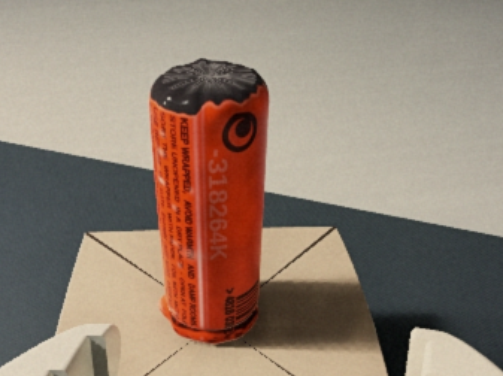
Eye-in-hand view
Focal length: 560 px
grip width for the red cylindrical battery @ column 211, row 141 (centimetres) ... 1.9
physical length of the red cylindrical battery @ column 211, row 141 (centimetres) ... 5.3
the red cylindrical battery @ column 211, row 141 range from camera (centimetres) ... 8.5
